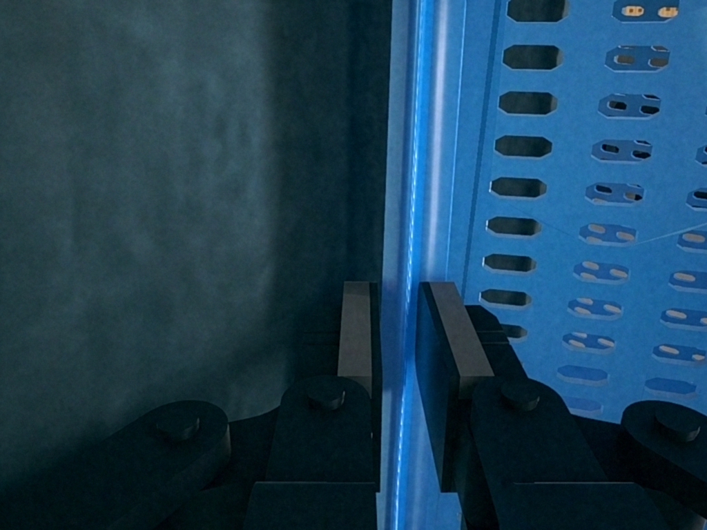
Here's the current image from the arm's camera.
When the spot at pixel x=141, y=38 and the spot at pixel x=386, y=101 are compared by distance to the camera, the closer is the spot at pixel x=141, y=38.
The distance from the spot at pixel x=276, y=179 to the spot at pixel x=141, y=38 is 1.5 inches.
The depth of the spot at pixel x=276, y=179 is 4.4 inches.
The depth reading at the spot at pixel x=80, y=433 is 3.2 inches.
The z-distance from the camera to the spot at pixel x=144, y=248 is 3.4 inches.
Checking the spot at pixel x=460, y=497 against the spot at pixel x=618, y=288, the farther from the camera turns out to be the spot at pixel x=618, y=288.
